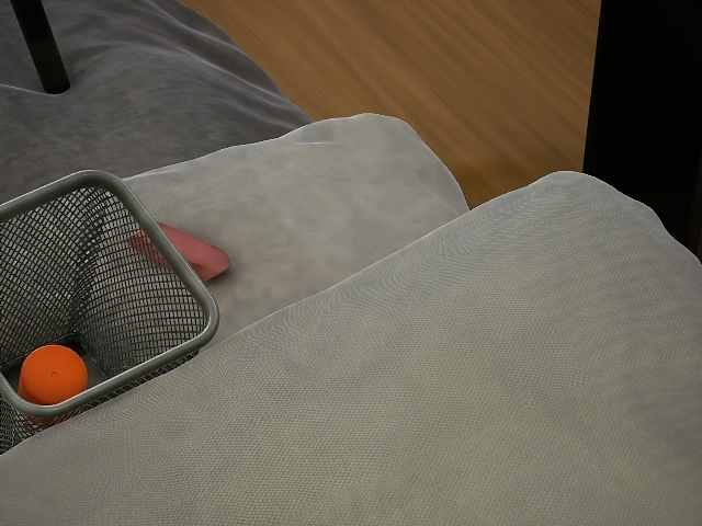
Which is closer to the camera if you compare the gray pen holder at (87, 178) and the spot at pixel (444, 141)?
The gray pen holder at (87, 178)

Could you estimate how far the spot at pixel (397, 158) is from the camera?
1.16 m

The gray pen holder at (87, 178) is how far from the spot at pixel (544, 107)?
1.69 m

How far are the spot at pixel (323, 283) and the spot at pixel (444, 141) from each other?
1.45 m

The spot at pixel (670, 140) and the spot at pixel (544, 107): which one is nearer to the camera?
The spot at pixel (670, 140)

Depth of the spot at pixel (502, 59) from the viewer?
2.64 m

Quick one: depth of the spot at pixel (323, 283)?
1.04 m

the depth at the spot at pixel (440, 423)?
0.80 m

